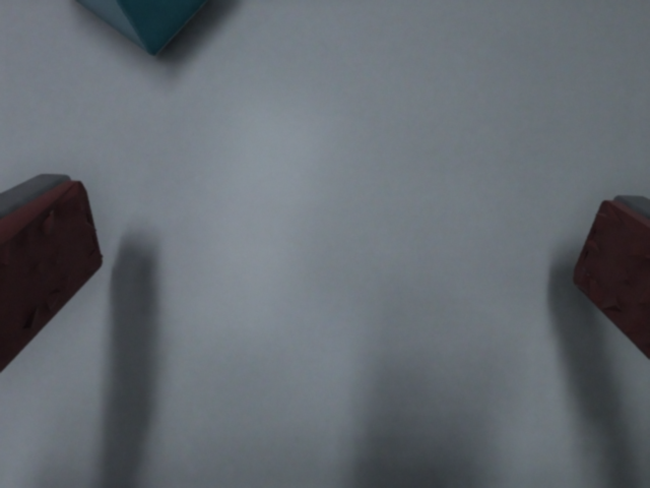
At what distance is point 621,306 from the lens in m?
0.065

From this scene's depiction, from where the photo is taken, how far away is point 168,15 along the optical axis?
0.310 feet

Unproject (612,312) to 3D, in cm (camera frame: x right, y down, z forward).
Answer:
(4.6, 1.1, 6.6)

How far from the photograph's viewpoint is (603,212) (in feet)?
0.227

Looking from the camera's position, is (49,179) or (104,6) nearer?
(49,179)

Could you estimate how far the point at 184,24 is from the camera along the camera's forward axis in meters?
0.101

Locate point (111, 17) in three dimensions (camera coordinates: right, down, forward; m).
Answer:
(-0.049, -0.052, 0.094)

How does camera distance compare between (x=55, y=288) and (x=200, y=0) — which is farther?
(x=200, y=0)

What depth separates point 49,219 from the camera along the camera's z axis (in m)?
0.060

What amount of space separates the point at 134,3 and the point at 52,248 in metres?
0.055

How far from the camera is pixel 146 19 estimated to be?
0.295ft

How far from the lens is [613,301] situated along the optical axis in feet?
0.213

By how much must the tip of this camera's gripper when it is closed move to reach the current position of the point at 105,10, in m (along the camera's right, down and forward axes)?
(-0.052, -0.050, 0.019)

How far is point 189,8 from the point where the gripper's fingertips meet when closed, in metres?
0.070

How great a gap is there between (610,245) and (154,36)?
0.102 m

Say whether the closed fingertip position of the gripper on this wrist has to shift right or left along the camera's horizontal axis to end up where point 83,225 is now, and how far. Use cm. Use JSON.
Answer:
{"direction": "left", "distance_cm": 4.4}

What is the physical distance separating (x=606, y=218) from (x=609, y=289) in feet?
0.038

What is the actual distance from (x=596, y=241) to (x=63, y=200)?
8.8cm

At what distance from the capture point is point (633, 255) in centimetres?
6.2

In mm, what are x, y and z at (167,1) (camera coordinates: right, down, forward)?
(-35, -54, 92)

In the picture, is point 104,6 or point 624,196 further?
point 104,6

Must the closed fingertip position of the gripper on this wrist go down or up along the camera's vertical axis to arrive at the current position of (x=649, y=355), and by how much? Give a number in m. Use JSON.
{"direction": "down", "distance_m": 0.018}

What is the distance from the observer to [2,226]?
0.053 metres
